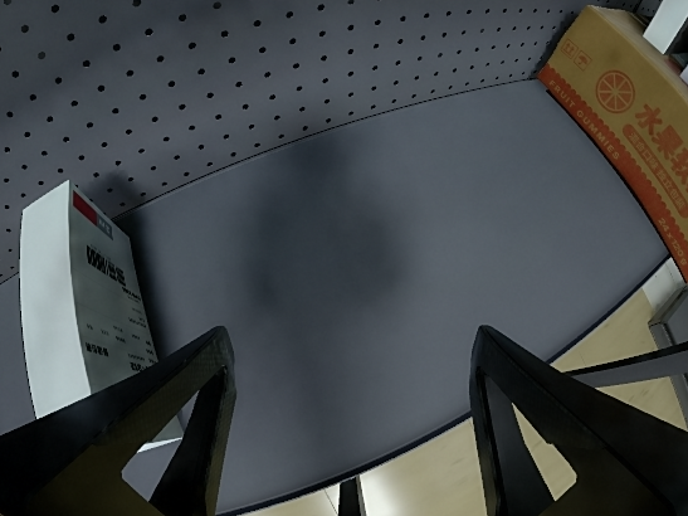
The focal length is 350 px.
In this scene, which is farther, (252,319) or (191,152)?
(191,152)

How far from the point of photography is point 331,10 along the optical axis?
222 mm

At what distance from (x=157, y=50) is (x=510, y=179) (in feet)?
1.042

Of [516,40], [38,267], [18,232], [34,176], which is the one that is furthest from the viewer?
[516,40]

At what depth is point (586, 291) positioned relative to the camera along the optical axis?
0.834 ft

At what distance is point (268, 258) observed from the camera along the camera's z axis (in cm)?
26.8

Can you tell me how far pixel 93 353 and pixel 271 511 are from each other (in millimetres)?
1275

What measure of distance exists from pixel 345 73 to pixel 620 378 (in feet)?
2.484

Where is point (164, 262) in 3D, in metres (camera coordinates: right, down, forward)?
(-0.152, 0.005, 0.267)

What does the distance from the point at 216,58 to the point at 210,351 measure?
23.0 cm

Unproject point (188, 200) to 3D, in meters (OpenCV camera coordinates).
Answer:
(-0.141, -0.051, 0.290)

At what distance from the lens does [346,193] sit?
290 mm

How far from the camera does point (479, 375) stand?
0.093 meters

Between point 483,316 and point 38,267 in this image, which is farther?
point 483,316

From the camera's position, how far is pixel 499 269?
0.863ft

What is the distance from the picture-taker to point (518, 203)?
0.943ft

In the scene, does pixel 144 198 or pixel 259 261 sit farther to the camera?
pixel 144 198

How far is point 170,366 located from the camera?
2.73 inches

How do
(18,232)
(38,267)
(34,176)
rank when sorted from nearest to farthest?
(38,267) → (34,176) → (18,232)

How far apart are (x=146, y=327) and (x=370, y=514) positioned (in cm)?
123.1

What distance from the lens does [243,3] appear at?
7.42 inches

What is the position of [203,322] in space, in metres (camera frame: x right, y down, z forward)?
(-0.108, 0.050, 0.248)

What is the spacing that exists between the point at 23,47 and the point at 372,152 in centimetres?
30.1
